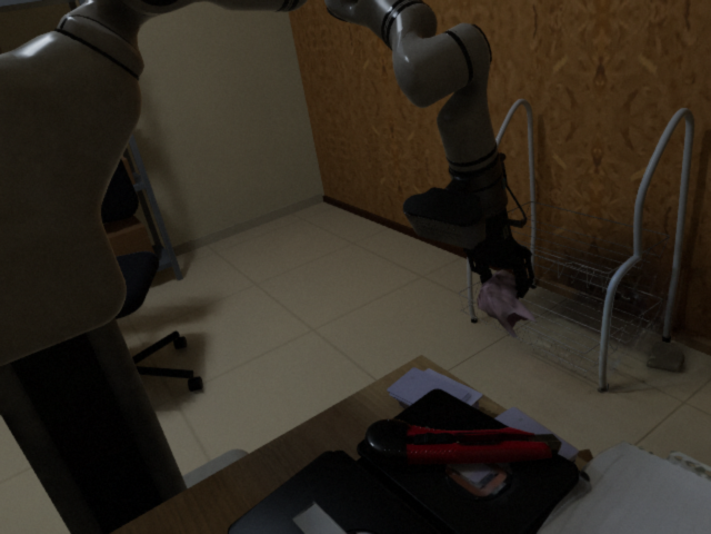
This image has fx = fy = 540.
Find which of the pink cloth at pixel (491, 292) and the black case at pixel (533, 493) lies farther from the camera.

pink cloth

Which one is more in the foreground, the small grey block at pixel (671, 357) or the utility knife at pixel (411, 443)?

utility knife

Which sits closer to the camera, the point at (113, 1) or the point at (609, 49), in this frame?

point at (113, 1)

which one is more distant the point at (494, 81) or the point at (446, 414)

point at (494, 81)

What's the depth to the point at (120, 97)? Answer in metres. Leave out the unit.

0.510

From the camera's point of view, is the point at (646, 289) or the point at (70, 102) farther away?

point at (646, 289)

